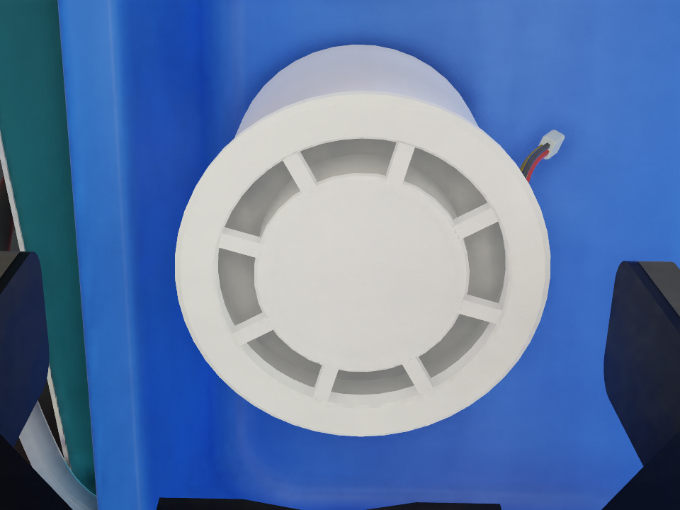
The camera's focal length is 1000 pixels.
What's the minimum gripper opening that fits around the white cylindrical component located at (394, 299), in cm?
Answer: Probably around 5.6 centimetres.
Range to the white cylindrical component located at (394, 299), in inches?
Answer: Somewhere near 6.0 inches.
